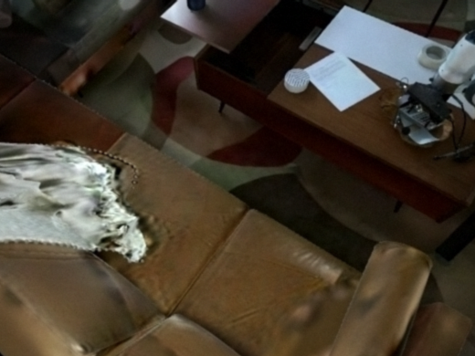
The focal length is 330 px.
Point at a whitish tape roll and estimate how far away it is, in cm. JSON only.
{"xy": [442, 53], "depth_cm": 143.8}
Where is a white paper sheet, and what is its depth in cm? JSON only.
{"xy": [337, 81], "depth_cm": 145.5}
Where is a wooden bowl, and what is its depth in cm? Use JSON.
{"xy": [438, 133], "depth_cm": 128.4}
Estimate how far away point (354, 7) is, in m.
2.178
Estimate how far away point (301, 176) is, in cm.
175.0
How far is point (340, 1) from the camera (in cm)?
221.1
